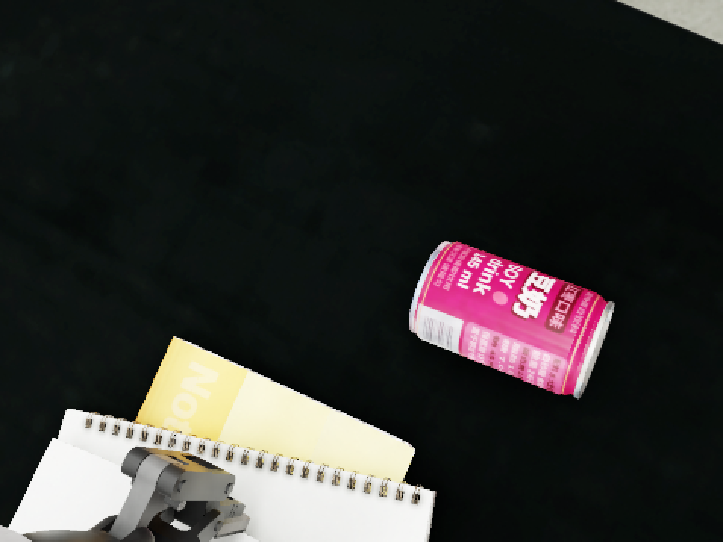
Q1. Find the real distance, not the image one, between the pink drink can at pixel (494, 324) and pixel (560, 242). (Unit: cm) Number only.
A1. 7.6

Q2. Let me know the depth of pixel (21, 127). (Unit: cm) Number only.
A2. 57.8

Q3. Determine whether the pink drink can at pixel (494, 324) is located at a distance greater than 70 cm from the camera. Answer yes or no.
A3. No

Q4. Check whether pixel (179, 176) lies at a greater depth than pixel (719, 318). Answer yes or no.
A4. Yes

